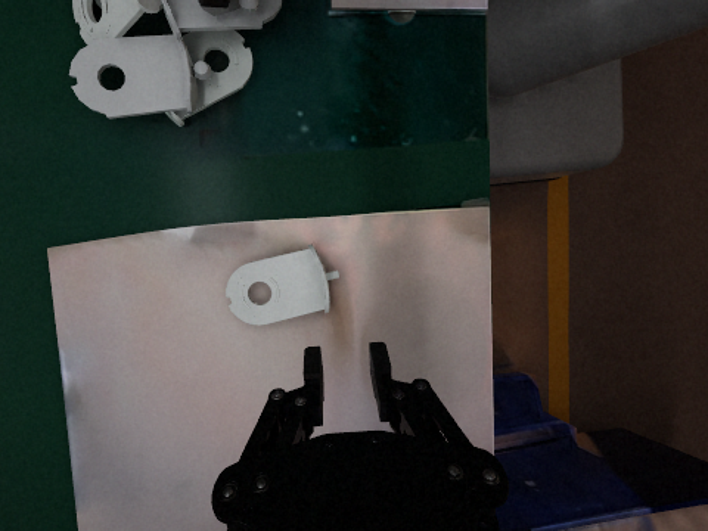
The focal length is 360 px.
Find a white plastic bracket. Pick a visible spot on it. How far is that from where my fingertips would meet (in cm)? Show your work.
Where the fingertips would meet: at (346, 361), depth ≈ 17.7 cm
White plastic bracket: at (160, 90), depth ≈ 27.2 cm
Ahead = object depth - fingertip depth = 27.2 - 17.7 = 9.5 cm
Right of the fingertips ≈ -13.2 cm
Down from the fingertips ≈ -17.7 cm
Straight-line distance = sqrt(ahead^2 + right^2 + down^2) = sqrt(9.5^2 + (-13.2)^2 + (-17.7)^2) = 24.0 cm
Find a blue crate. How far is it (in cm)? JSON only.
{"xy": [540, 431], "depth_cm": 106.4}
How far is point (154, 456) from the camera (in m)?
0.32
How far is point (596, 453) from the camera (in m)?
1.01
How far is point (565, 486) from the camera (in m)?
0.84
